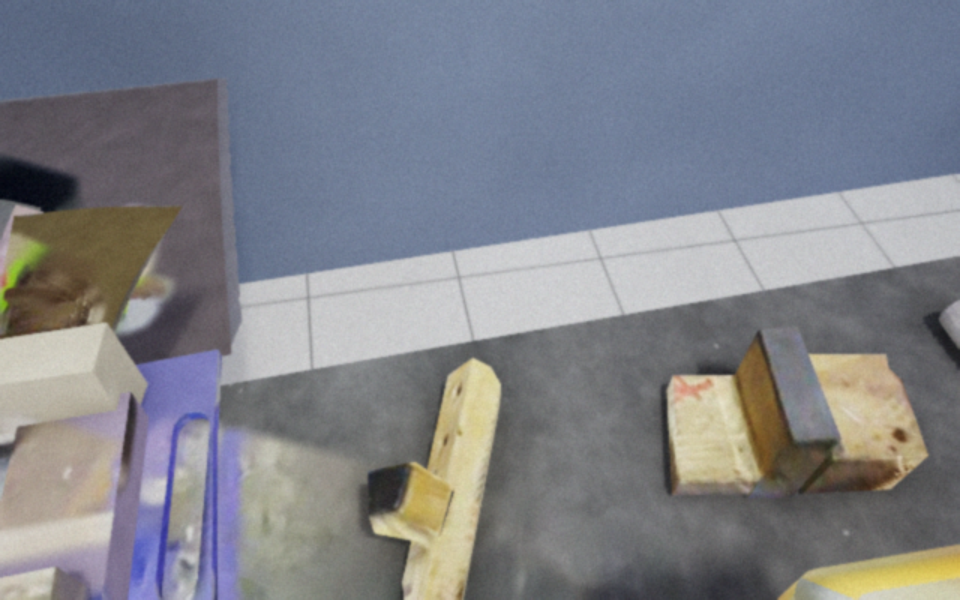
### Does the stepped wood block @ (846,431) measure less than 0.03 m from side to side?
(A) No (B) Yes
A

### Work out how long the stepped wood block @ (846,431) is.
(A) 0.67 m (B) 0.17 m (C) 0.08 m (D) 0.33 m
C

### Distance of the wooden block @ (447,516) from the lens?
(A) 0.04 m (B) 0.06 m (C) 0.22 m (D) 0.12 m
C

